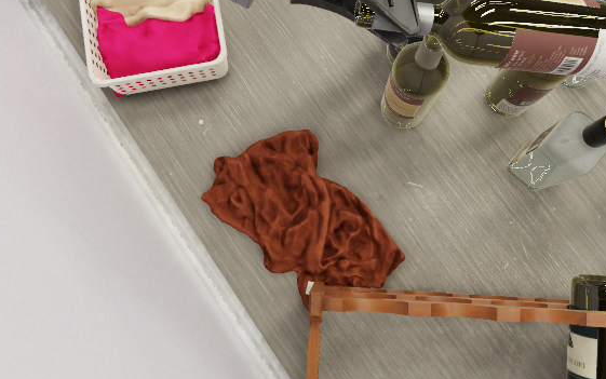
Question: In this picture, how far from the camera is the brown cloth at [311, 216]? (Unit: inches) Roughly is fine.
Answer: Approx. 34 in.

Question: In this picture, how far from the camera is the brown wooden wine rack at [470, 307]? (Unit: inches) Roughly is fine.
Answer: Approx. 25 in.

Question: In this picture, how far from the camera is the clear square glass bottle at [568, 144]? (Unit: inches) Roughly is fine.
Answer: Approx. 27 in.

Question: In this picture, how far from the camera is the white plastic basket at [102, 79]? (Unit: inches) Roughly is fine.
Answer: Approx. 35 in.

Question: In this picture, how far from the camera is point [381, 13]? (Unit: inches) Roughly is fine.
Answer: Approx. 20 in.

Question: In this picture, how far from the camera is point [369, 286]? (Unit: inches) Roughly is fine.
Answer: Approx. 34 in.

Question: Depth to point [250, 324], please. (Unit: inches) Roughly is fine.
Answer: Approx. 35 in.

